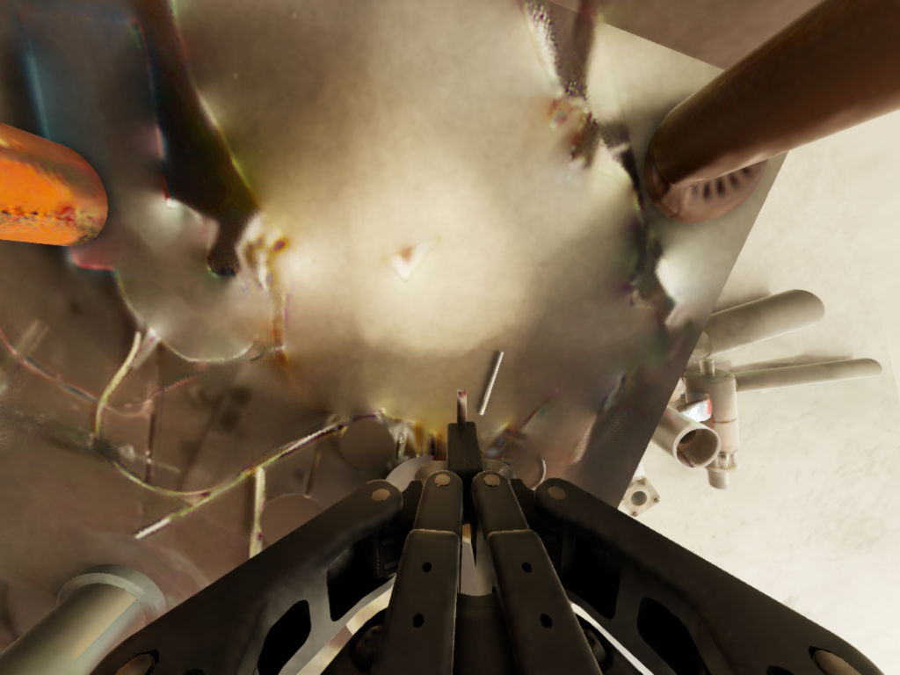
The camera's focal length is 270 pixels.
**Question:** To get the tool pointing straight at the upright rusty pipe at pixel (734, 111), which way do I go and by how much?
(A) left by 5.5 inches, down by 6.4 inches
(B) left by 5.5 inches, up by 6.4 inches
(C) right by 5.5 inches, up by 6.4 inches
(D) right by 5.5 inches, down by 6.4 inches
**Answer:** C

**Question:** Is the gripper going to be short of the upright rusty pipe at pixel (734, 111) even after moving 1 inch in the direction it points?
(A) Yes
(B) No
**Answer:** A

